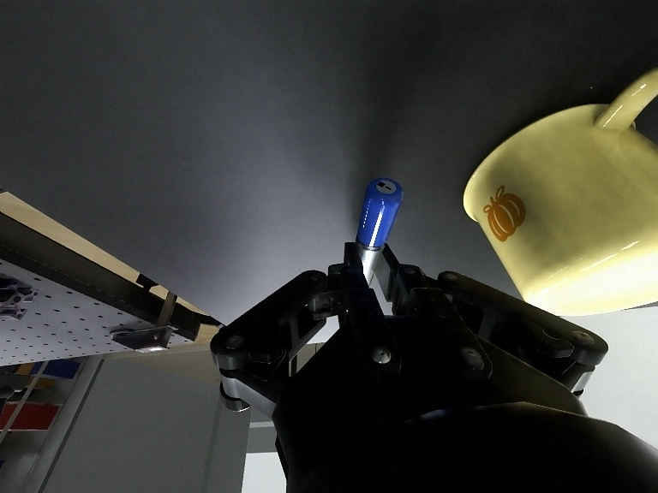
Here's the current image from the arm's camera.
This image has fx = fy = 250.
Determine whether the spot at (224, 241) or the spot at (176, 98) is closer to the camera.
the spot at (176, 98)
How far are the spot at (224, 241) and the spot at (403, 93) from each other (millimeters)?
approximately 175 mm
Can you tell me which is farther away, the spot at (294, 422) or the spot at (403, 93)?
the spot at (403, 93)
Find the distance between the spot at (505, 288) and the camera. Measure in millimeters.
approximately 313 mm
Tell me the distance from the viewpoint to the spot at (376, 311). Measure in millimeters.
approximately 88 mm
